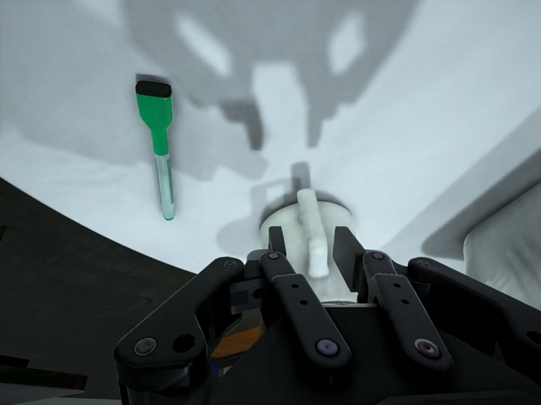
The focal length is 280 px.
Operator: How far back from the lens is the green marker seen at (x=165, y=190)?
Robot: It's roughly 21.4 cm from the lens.
Operator: How far back from the lens is pixel (x=305, y=156)?
Robot: It's roughly 21.3 cm from the lens.
Operator: How far back from the lens is pixel (x=125, y=390)?
Robot: It's roughly 7.8 cm from the lens.
Operator: How far back from the lens is pixel (x=122, y=230)?
Robot: It's roughly 26.6 cm from the lens.
Operator: How far back from the lens is pixel (x=373, y=139)?
Robot: It's roughly 20.6 cm from the lens.
Operator: How far back from the lens is pixel (x=435, y=294)?
Robot: It's roughly 12.4 cm from the lens.
Operator: Please estimate how far the green marker seen at (x=165, y=190) lies from pixel (x=305, y=156).
Robot: approx 11.0 cm
